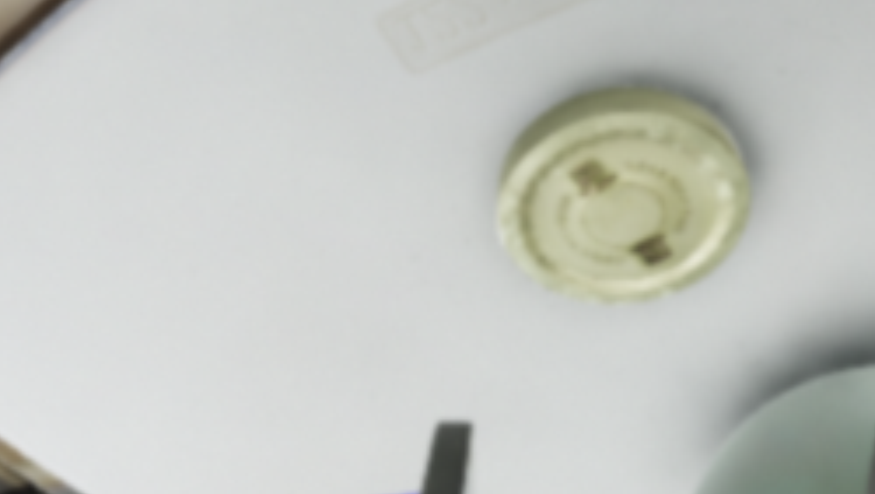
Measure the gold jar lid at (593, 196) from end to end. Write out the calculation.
Physical size ≈ 6.4 cm
Opposite edges: (497, 196), (751, 196)
Size in pixels = 751 − 497 = 254 px
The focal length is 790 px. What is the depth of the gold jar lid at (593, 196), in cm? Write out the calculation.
Distance from the camera = focal length × physical size ÷ size in pixels = 790 × 6.4 ÷ 254 = 19.9 cm
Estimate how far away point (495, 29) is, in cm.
17.0
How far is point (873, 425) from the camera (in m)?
0.209
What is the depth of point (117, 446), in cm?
29.8
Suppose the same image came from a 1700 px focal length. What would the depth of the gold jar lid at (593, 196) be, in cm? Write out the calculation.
Distance from the camera = focal length × physical size ÷ size in pixels = 1700 × 6.4 ÷ 254 = 42.8 cm
